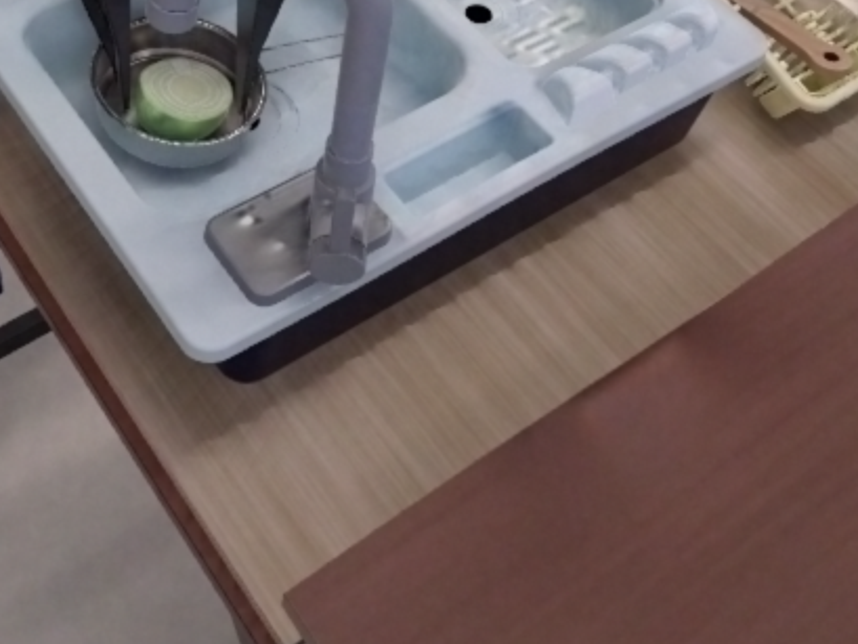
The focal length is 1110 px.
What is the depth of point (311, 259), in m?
0.49
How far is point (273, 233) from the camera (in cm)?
52.8
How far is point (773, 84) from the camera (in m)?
0.74
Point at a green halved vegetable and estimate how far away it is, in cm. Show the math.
Position in the image: (168, 108)
Edge pixels: (136, 99), (232, 99)
Span in the image = 232 - 136 = 96 px
Physical span ≈ 5.4 cm
Depth = focal length · physical span / span in the image = 1110 · 5.4 / 96 = 62.4 cm
